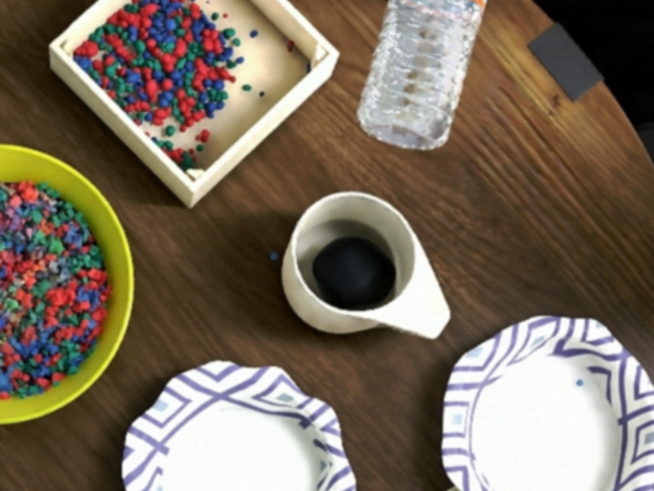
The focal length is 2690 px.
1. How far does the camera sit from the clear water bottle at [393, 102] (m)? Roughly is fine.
1.7 m
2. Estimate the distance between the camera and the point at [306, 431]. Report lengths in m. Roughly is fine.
1.8 m
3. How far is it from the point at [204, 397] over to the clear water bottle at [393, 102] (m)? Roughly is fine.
0.2 m
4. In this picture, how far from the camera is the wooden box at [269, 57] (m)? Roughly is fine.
1.8 m
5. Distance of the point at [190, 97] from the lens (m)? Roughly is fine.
1.8 m
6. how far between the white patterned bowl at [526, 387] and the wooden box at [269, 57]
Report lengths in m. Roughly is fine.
0.3 m
